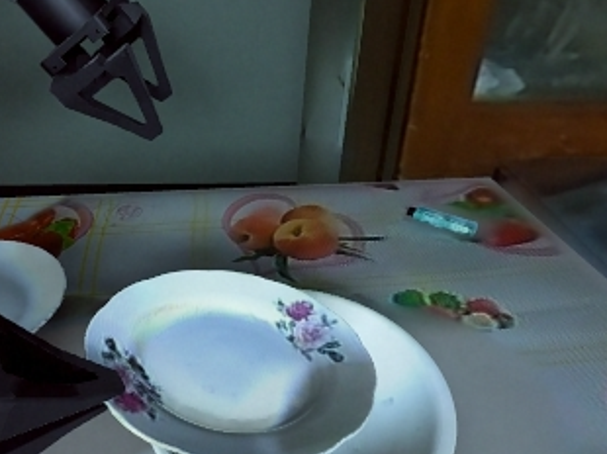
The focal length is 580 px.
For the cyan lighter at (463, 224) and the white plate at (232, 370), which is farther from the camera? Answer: the cyan lighter
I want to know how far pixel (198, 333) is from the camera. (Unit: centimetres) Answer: 35.9 cm
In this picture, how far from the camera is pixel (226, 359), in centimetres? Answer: 34.4 cm
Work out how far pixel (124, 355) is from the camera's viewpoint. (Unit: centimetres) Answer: 31.3 cm
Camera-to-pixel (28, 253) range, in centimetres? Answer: 52.1 cm
